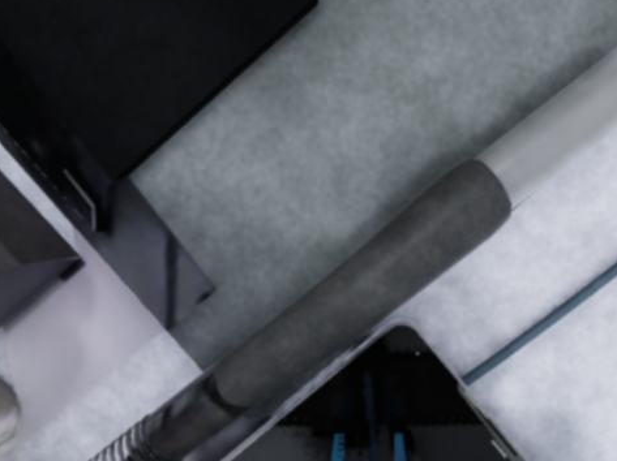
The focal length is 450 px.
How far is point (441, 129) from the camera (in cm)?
16.9
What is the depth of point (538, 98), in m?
0.168
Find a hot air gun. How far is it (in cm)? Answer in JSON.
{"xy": [159, 443], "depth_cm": 15.8}
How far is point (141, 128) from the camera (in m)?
0.163
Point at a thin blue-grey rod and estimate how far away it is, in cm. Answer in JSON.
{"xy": [523, 341], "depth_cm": 18.8}
